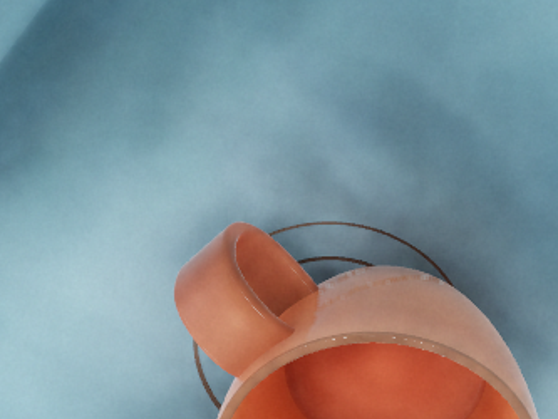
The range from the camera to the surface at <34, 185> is 7.6 inches.
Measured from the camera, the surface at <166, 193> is 7.6 inches away.
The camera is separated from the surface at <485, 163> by 7.2 inches.
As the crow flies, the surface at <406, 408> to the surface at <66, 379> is 2.8 inches.
